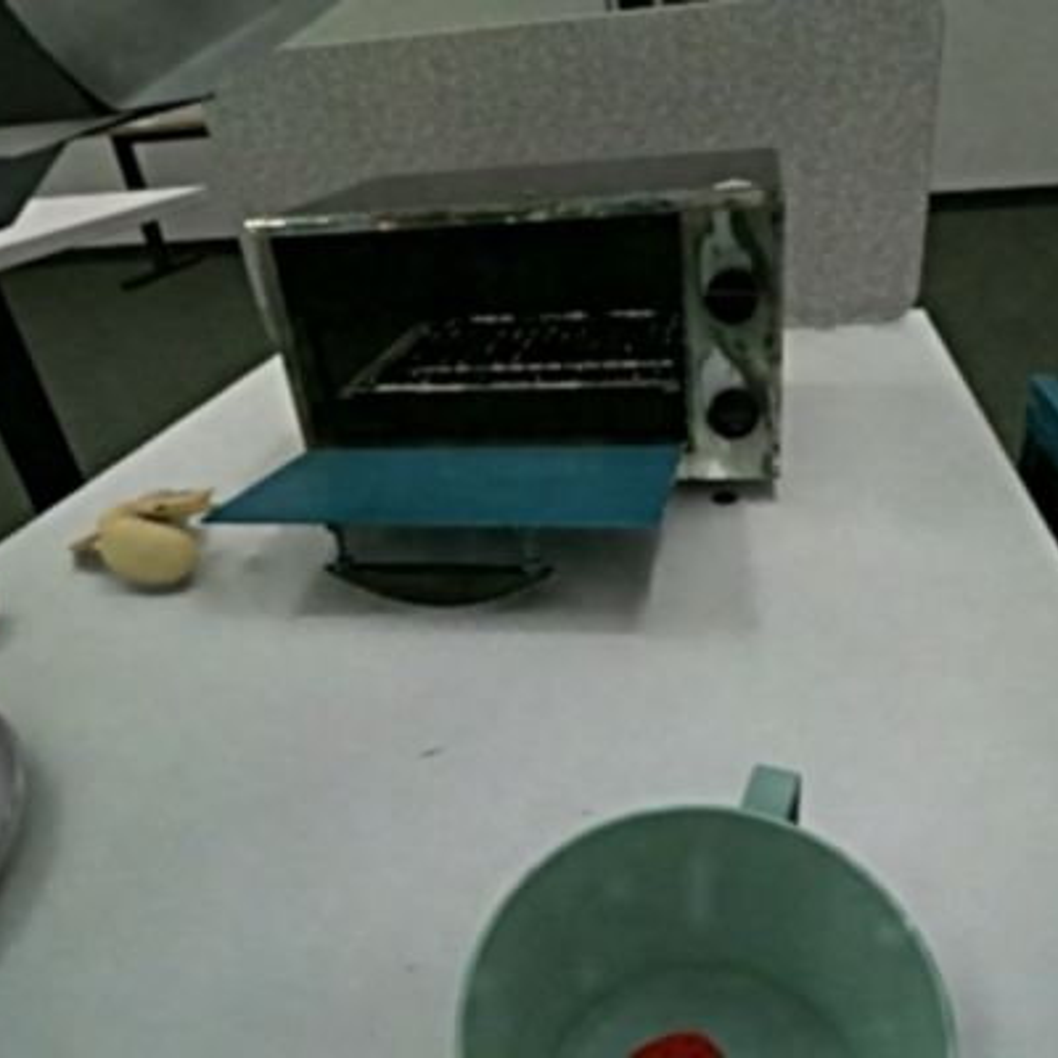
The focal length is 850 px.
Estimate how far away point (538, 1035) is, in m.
0.271
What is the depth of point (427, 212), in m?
0.571
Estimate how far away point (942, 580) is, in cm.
50.9
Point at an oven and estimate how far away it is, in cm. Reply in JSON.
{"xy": [342, 313], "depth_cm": 68.4}
